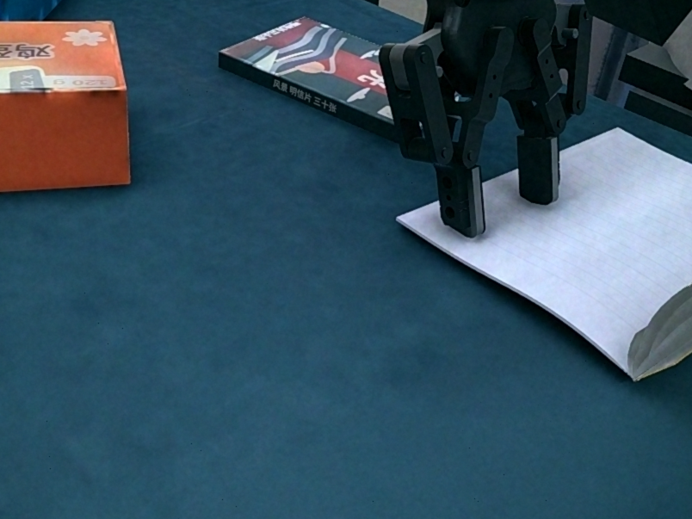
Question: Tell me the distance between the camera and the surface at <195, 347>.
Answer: Around 15.0 inches.

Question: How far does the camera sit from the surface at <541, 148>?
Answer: Around 19.0 inches.

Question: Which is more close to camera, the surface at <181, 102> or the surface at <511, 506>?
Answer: The surface at <511, 506>.

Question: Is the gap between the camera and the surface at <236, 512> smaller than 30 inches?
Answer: Yes.

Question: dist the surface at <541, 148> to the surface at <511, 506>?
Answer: Around 8.6 inches.

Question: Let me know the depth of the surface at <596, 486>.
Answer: Around 13.6 inches.

